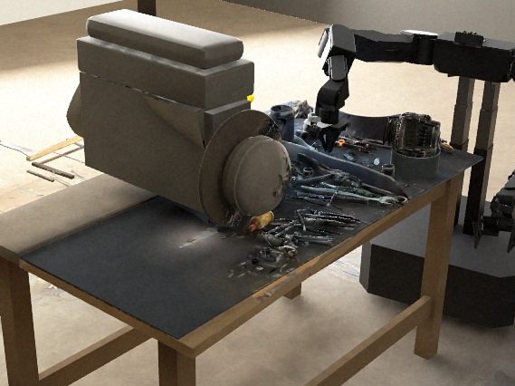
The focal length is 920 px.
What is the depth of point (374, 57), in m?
3.089
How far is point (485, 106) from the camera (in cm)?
326.4
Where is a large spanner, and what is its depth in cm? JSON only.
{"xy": [380, 203], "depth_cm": 253.8}
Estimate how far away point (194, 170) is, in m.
2.289
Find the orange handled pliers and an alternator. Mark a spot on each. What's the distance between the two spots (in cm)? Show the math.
Orange handled pliers: pixel (338, 143), depth ~ 291.6 cm
Alternator: pixel (424, 135), depth ~ 266.5 cm
Difference across the image ~ 23.9 cm
Depth difference = 291.6 - 266.5 = 25.1 cm
Straight-line distance = sqrt(difference across the image**2 + depth difference**2) = sqrt(23.9**2 + 25.1**2) = 34.7 cm
